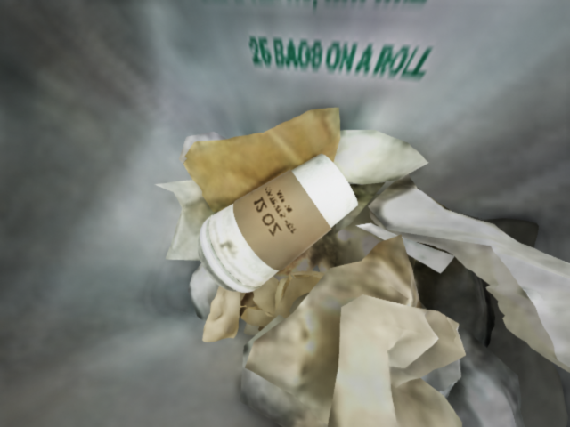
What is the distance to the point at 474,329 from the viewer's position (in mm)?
148

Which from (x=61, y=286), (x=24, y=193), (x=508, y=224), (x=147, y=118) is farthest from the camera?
(x=508, y=224)

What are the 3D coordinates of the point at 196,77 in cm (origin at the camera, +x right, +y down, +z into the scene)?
(-7.4, -11.3, 14.3)

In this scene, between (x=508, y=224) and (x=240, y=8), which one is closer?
(x=240, y=8)

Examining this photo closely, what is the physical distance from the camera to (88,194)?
14.8cm

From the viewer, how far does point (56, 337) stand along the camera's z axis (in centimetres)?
13.7

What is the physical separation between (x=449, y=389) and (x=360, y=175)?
6.51 inches

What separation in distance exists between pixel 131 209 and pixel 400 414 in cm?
25.4

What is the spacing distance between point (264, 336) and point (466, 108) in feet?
0.64

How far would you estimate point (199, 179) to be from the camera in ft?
0.61

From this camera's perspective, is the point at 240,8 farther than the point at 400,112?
No

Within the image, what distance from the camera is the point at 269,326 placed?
14.4cm

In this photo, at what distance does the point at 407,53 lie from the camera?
0.10 meters

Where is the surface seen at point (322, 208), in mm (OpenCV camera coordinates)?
(29, -4, 134)

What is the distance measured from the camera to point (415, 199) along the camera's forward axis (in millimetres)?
146

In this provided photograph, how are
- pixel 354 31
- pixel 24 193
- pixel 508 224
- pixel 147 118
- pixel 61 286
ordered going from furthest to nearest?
1. pixel 508 224
2. pixel 147 118
3. pixel 61 286
4. pixel 24 193
5. pixel 354 31

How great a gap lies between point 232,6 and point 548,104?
0.637ft

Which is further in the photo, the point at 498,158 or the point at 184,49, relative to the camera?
the point at 498,158

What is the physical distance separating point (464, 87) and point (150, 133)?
0.27 metres

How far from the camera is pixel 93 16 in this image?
0.381 ft

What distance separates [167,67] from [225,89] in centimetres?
4.7

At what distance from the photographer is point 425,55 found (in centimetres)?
9.6

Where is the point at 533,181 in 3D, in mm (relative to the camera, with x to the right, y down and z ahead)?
(233, -30, 162)
